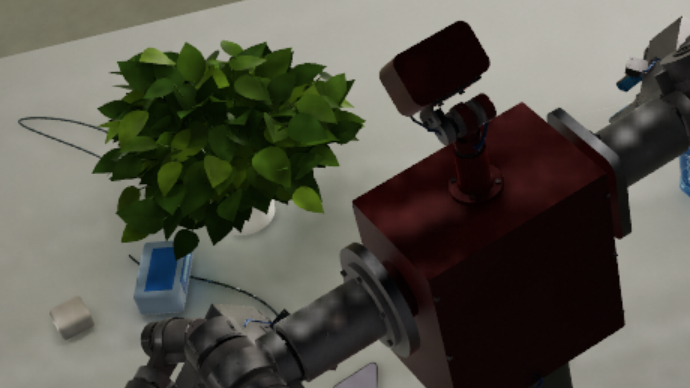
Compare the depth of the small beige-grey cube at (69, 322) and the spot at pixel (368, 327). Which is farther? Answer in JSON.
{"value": "small beige-grey cube at (69, 322)"}
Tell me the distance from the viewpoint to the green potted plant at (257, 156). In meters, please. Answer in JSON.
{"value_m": 2.94}
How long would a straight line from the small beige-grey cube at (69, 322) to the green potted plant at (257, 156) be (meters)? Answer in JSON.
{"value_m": 0.45}
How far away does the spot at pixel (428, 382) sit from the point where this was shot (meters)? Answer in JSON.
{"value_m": 2.36}
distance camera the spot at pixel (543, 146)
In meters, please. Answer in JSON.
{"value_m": 2.24}
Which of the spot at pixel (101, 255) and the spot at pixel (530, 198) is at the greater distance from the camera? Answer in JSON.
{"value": "spot at pixel (101, 255)"}
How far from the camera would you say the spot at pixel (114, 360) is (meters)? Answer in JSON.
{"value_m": 3.05}
